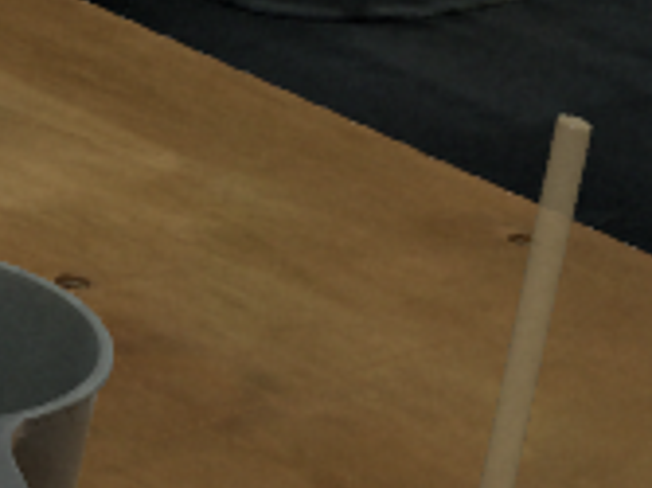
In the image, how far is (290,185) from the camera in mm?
916

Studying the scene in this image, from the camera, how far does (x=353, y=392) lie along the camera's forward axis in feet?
2.620

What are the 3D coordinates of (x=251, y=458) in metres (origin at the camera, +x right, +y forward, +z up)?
(-0.017, 0.758, -0.048)

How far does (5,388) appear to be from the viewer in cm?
69.2

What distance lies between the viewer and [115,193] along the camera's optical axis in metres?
0.893

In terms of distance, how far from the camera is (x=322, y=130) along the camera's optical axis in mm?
959

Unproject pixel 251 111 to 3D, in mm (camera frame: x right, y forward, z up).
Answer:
(-21, 965, 38)

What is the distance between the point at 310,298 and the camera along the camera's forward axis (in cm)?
84.6

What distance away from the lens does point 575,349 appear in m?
0.841

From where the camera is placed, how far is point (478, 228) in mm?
907

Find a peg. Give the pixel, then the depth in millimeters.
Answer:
[568,177], 703 millimeters

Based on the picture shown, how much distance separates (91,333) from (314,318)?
0.175 m
